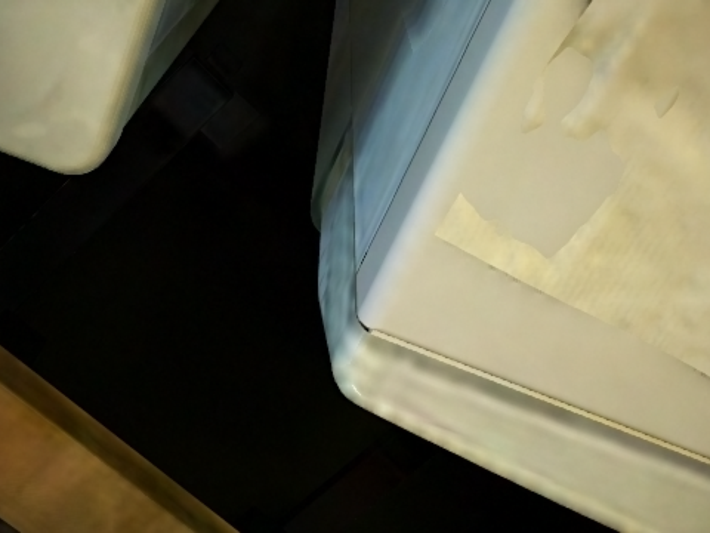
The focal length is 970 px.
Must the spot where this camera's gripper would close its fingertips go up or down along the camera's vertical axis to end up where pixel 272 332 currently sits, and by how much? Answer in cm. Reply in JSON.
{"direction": "down", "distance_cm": 8.1}

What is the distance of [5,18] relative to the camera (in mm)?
316

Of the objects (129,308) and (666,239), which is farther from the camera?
(129,308)

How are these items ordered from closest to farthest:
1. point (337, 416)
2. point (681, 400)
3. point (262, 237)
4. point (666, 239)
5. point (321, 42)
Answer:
point (666, 239) < point (681, 400) < point (321, 42) < point (262, 237) < point (337, 416)

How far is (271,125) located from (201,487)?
612 mm

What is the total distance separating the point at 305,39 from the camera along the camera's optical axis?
1.259 metres

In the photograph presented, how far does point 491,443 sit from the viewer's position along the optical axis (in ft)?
0.946

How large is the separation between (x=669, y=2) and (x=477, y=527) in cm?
146.0

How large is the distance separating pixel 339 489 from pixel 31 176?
62.2 cm

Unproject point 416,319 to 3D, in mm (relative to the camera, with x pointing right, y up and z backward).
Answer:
(17, -15, -270)

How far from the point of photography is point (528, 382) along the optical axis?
0.917 feet

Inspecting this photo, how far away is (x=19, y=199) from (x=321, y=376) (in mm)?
500

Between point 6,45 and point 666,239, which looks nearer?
point 666,239

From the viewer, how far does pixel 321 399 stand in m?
1.488

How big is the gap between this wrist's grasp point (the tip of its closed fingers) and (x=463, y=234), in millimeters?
176

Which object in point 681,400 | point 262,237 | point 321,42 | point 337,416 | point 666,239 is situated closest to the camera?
point 666,239

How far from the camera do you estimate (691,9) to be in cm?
23.0

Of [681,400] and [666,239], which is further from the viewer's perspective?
[681,400]

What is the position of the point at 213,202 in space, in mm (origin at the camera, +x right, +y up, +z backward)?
(-196, 89, -1352)

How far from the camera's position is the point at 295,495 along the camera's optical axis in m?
1.563

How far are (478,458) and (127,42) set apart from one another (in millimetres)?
175

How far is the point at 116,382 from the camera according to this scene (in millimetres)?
1472

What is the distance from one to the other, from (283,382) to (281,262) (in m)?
0.200

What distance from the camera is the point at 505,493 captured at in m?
1.567

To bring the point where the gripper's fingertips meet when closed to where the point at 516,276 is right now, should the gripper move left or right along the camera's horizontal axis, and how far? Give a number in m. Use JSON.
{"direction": "right", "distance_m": 0.038}

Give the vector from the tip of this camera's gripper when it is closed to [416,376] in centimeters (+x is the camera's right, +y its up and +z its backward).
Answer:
(1.1, -1.5, -19.2)

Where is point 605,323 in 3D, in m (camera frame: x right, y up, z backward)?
(0.071, -0.016, -0.272)
